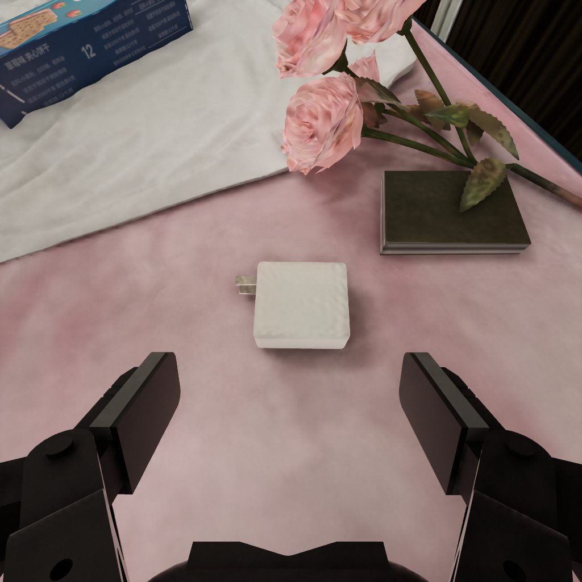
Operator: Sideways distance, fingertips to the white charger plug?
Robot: Right 0.4 in
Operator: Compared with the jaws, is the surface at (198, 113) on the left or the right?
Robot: Left
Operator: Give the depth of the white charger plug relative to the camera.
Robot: 6.6 in
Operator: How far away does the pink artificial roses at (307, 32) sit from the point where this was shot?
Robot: 6.7 in
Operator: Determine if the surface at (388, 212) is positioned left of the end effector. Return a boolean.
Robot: False
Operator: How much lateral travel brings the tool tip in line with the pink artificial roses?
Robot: Right 0.4 in
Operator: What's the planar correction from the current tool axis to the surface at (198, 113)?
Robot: Left 3.2 in; up 4.9 in
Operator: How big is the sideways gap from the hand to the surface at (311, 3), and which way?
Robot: Right 0.5 in
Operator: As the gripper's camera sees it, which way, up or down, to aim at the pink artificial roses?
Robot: Up
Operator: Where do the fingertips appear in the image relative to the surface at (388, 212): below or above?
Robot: Below
